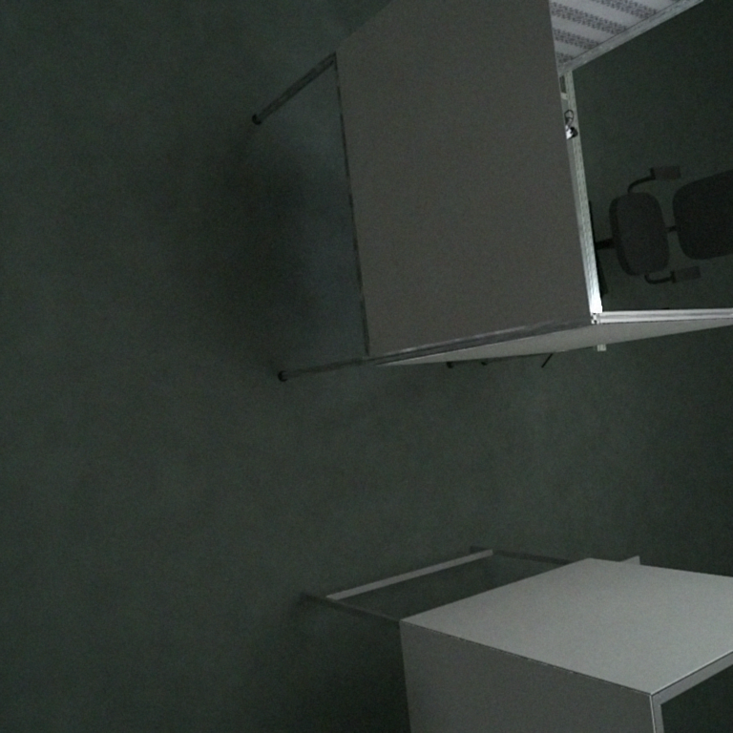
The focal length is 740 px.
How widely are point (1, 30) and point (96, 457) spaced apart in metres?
1.686

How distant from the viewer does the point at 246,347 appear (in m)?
3.297

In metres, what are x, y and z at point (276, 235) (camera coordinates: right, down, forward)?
(-0.421, -0.612, 3.444)

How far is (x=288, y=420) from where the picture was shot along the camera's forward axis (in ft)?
11.097

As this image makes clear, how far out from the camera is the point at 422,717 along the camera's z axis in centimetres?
263.1

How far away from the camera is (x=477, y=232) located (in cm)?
226.1

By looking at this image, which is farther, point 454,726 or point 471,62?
point 454,726

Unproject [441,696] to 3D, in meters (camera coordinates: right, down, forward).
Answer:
(0.258, 1.134, 2.537)

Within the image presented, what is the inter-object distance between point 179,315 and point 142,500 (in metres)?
0.781

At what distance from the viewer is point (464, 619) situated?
8.639ft

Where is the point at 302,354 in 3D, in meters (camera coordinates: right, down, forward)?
(-0.302, -0.056, 3.458)

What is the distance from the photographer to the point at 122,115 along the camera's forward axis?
3.077 meters

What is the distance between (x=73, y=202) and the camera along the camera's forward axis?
2.927m

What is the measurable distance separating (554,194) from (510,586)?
169.0cm

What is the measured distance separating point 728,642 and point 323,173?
2.625 metres

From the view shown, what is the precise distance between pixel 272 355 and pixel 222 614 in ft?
3.732

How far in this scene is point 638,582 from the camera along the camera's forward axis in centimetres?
286.7

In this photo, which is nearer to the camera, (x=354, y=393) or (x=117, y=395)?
(x=117, y=395)

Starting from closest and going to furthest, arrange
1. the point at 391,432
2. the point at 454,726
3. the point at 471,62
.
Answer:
the point at 471,62
the point at 454,726
the point at 391,432

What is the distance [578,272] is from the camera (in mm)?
1977

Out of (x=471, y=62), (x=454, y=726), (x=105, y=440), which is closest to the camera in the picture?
(x=471, y=62)

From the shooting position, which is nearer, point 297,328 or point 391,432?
point 297,328

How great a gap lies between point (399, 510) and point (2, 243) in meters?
2.141
